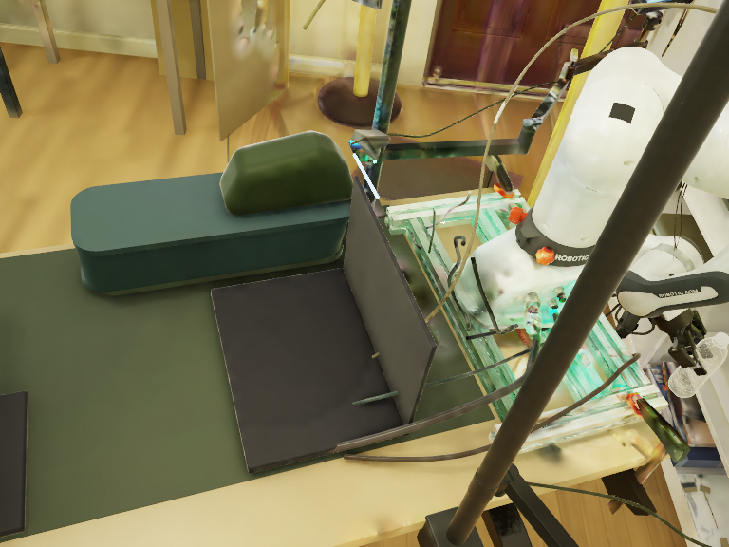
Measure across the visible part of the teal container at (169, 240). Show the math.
Actual span ~ 17.5 cm
Endpoints: (206, 173), (218, 280)
Apparent span = sqrt((218 - 206)**2 + (280 - 173)**2) = 108 px
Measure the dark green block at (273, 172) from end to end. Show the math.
Actual span ~ 19.9 cm
Endpoints: (220, 181), (347, 162)
Apparent span = sqrt((347 - 220)**2 + (181 - 162)**2) = 128 px
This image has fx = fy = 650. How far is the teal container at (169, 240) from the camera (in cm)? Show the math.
Depth = focal length * actual span / apparent span = 650 * 17.5 / 108 = 105.3 cm
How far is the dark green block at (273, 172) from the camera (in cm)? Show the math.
Depth = focal length * actual span / apparent span = 650 * 19.9 / 128 = 101.1 cm
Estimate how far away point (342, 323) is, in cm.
102.8
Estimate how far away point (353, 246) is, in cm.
102.6
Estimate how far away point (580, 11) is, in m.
2.715
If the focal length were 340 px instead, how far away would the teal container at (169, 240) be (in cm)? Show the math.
Depth = focal length * actual span / apparent span = 340 * 17.5 / 108 = 55.1 cm
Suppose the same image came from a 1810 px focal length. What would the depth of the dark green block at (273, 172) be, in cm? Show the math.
Depth = focal length * actual span / apparent span = 1810 * 19.9 / 128 = 281.4 cm
